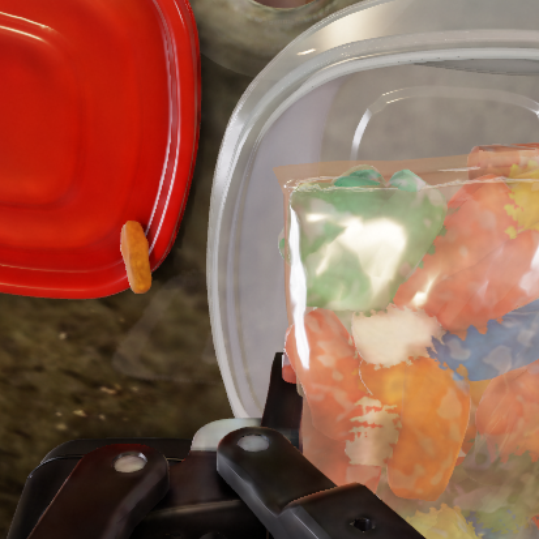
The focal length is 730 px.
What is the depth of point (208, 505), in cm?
10.9
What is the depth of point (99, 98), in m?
0.270
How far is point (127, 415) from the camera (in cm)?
35.8
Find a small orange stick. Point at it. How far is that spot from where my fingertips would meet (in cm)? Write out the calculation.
Where the fingertips would meet: at (458, 381), depth ≈ 16.7 cm
Small orange stick: at (133, 252), depth ≈ 28.6 cm
Forward = object depth − fingertip depth = 28.6 − 16.7 = 11.9 cm
Right of the fingertips ≈ -10.2 cm
Down from the fingertips ≈ -3.2 cm
Distance = √(forward² + right² + down²) = √(11.9² + (-10.2)² + (-3.2)²) = 16.0 cm
